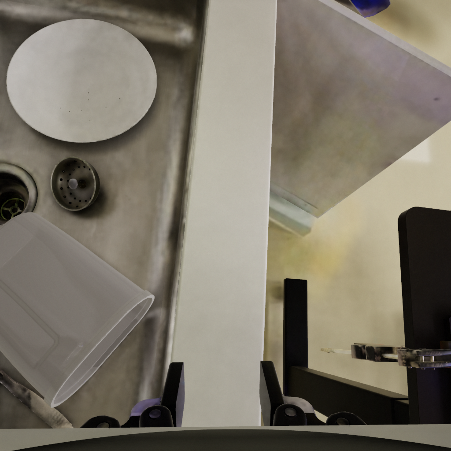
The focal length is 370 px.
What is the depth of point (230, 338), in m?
0.40
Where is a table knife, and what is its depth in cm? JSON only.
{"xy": [60, 422], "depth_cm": 47.0}
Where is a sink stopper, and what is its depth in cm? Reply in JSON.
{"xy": [84, 182], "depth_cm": 55.1}
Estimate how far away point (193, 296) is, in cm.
40.9
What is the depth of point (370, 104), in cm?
74.3
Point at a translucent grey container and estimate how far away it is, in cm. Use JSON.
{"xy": [50, 339], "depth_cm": 41.9}
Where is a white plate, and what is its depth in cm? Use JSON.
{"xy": [68, 69], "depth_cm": 61.6}
